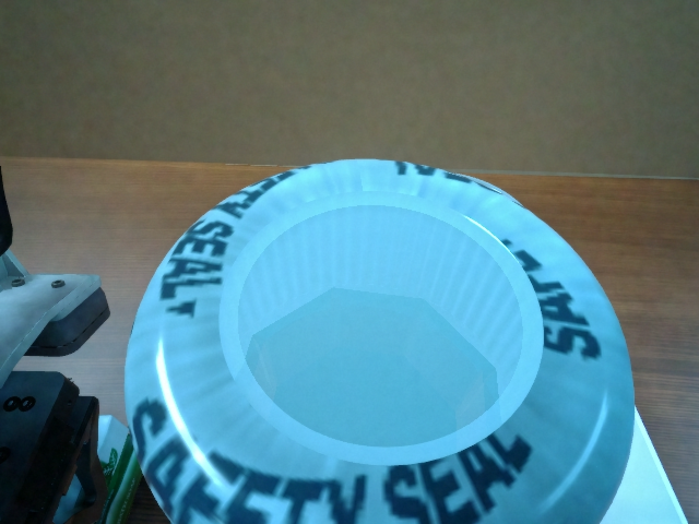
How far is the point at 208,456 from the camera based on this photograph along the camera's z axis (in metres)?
0.020

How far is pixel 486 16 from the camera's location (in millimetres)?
330

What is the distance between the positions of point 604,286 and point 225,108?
39.9 centimetres

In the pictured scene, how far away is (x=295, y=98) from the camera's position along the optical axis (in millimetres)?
400

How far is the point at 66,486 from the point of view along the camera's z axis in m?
0.175

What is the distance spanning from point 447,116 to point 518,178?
4.51 inches

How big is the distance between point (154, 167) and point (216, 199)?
9.8 centimetres

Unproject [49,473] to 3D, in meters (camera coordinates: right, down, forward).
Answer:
(-0.117, 0.083, 0.159)

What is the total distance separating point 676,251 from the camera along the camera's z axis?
1.262ft

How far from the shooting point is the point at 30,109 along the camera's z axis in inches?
16.92

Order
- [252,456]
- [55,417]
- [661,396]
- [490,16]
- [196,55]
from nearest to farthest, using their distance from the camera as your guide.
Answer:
1. [252,456]
2. [55,417]
3. [661,396]
4. [490,16]
5. [196,55]

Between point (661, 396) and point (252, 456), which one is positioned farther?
point (661, 396)

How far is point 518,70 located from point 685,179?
0.249 meters

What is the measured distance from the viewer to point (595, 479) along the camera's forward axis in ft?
0.064

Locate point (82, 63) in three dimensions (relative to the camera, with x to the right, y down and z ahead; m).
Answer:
(-0.254, -0.188, 0.386)

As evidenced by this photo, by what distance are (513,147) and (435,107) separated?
0.100 meters

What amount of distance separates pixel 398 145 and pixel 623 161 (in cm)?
24.1

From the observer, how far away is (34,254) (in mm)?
388

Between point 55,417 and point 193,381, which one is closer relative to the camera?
point 193,381

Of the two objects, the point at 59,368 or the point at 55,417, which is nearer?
the point at 55,417

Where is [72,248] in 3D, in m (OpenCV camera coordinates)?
(-0.268, -0.013, 0.393)

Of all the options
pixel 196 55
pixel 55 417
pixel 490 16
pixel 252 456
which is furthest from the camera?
pixel 196 55

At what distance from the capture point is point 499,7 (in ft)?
1.063
